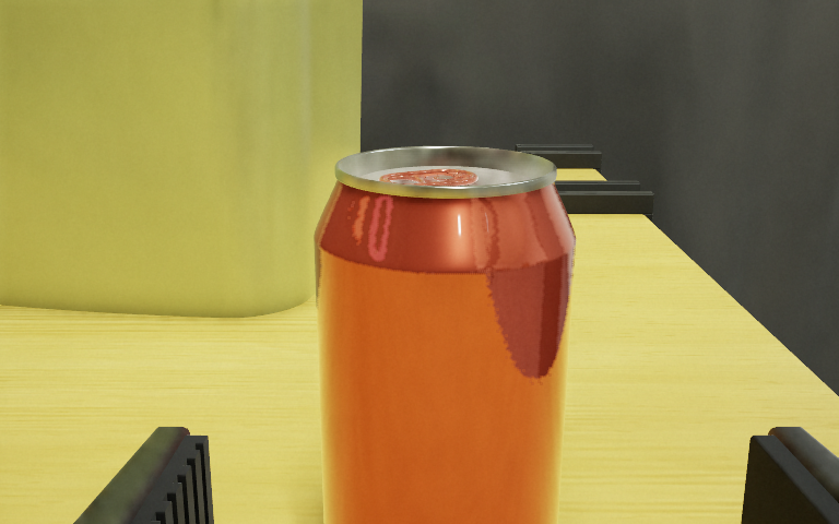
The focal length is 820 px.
Measured at the fingertips, my distance to the orange pop can is 2 in.
Relative to the gripper, pixel (7,402) is on the left.
The distance separating pixel (631,440) from the fingertips is 7 in.
The off-center distance of pixel (63,392) from the gripper centerline is 6 in to the left.
Pixel (63,392) has a depth from the camera of 13 in.
